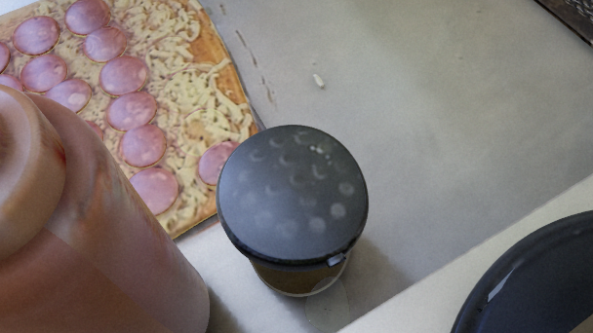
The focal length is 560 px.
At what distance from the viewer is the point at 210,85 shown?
416 millimetres

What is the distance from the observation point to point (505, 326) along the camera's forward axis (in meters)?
0.158

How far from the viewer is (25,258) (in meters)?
0.155

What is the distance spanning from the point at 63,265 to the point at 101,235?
14 mm

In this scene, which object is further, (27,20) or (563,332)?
(27,20)

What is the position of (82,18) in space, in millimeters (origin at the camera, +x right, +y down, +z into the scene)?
(-168, -117, 442)

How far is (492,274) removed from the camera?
16.8 centimetres

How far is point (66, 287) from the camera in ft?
0.543

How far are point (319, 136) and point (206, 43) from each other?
18.0 centimetres

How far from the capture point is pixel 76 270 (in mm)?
164

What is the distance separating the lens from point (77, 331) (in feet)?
0.640

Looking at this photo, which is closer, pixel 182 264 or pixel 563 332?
pixel 563 332

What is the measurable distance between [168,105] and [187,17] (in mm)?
82

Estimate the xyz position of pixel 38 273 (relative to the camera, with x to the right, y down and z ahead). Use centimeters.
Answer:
(-7.1, 3.0, 15.6)

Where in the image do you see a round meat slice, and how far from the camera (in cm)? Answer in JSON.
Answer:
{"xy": [125, 79], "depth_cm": 41.6}

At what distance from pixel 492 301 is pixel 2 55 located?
40.8 cm

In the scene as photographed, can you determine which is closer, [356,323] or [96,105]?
[356,323]

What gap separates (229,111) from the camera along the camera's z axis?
0.407 m
